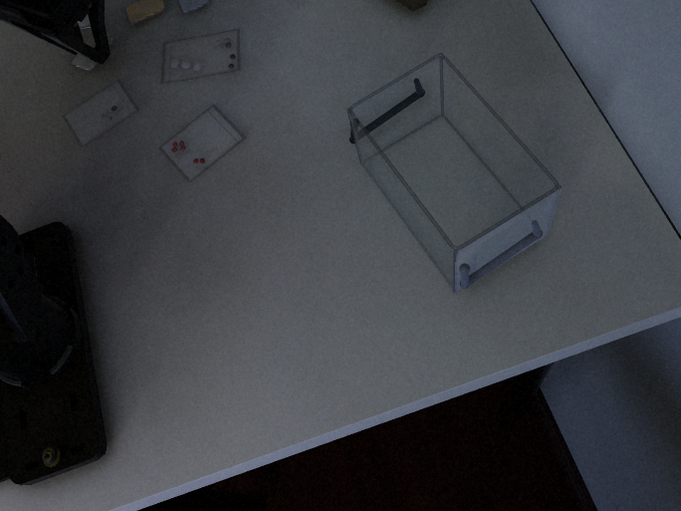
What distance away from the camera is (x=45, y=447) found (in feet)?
1.483

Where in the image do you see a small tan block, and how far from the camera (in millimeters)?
(132, 12), 621 millimeters

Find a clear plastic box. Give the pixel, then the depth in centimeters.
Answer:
[474, 215], 48.4 centimeters

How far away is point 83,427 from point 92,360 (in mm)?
53

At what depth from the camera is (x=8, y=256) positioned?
1.299ft

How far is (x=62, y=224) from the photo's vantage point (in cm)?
52.5

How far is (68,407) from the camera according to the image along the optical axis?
46.1cm

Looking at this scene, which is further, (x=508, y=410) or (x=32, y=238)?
(x=508, y=410)

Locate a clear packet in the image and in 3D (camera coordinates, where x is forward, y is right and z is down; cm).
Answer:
(226,47), at (58.5, -10.4, -19.0)

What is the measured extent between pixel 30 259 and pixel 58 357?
8.7 centimetres

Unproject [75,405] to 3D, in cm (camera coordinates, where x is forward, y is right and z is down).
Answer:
(46.8, -19.6, 11.1)

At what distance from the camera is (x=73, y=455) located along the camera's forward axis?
447 mm

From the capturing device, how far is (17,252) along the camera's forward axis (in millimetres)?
408

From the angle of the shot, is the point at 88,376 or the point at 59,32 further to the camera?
the point at 59,32

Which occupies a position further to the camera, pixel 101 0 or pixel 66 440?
pixel 101 0

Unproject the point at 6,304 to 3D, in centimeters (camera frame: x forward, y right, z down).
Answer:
(39.1, -20.6, 3.0)

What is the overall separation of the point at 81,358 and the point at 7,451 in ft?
0.267

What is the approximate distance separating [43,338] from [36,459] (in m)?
0.088

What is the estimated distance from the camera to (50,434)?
455 mm

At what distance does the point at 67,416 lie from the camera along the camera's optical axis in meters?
0.459
